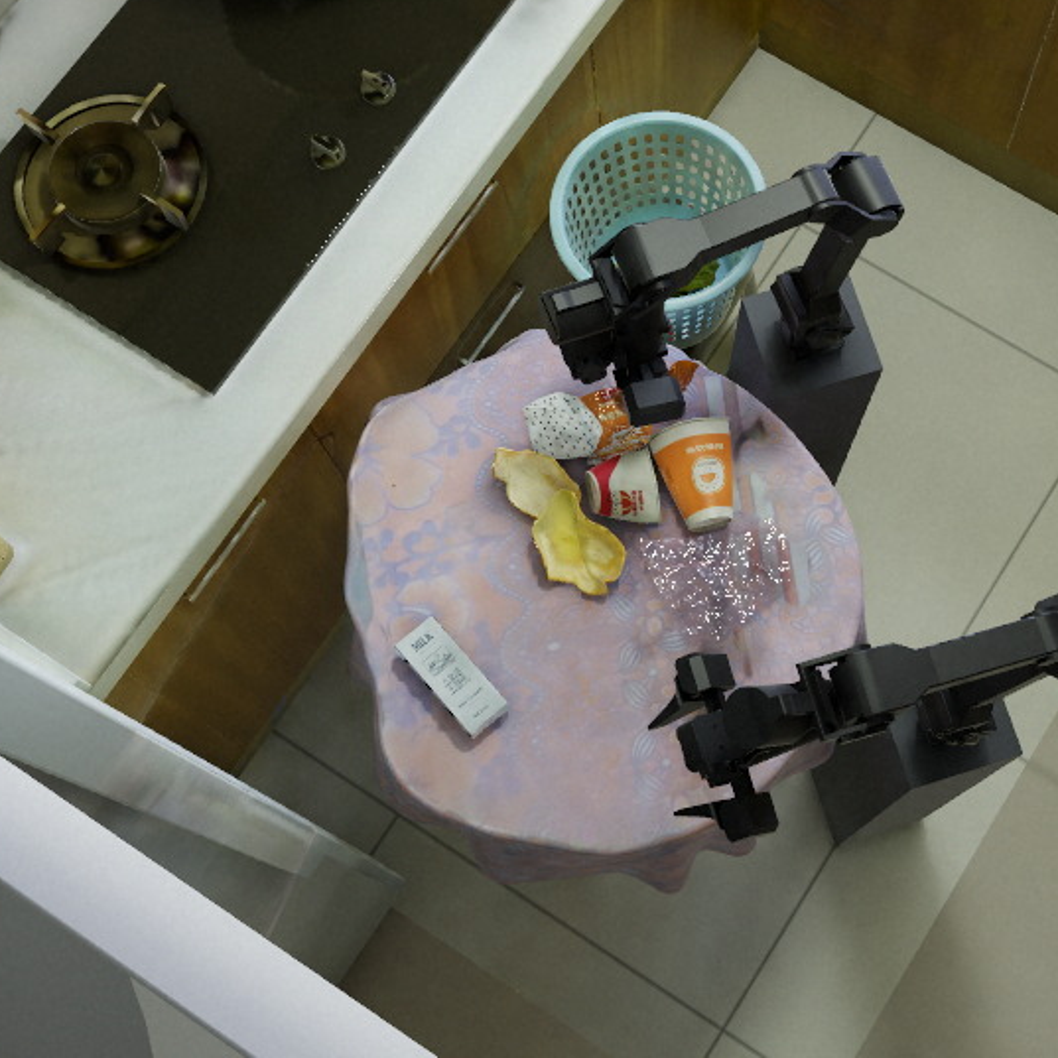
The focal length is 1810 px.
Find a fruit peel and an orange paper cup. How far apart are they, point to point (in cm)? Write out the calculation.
Fruit peel: pixel (578, 550), depth ≈ 215.6 cm
Orange paper cup: pixel (696, 440), depth ≈ 215.6 cm
Offset in the image plane ≈ 19.2 cm
Depth offset = 215.6 - 215.6 = 0.0 cm
Distance = √(offset in the image plane² + depth offset²) = √(19.2² + 0.0²) = 19.2 cm
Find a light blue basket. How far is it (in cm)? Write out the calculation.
Location: (747, 168)
Opposite edges: (549, 225), (730, 134)
Size in the image = √((730 - 549)² + (225 - 134)²) = 203 px
True size ≈ 26.7 cm
Depth = focal length · true size / size in the image = 1810 · 26.7 / 203 = 238.1 cm
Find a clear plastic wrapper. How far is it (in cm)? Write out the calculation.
Location: (698, 586)
Opposite edges: (662, 595), (789, 572)
Size in the image = √((789 - 662)² + (595 - 572)²) = 129 px
True size ≈ 15.4 cm
Depth = focal length · true size / size in the image = 1810 · 15.4 / 129 = 216.1 cm
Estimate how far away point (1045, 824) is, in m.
2.828
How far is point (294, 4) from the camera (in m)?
2.233
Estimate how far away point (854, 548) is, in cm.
218.2
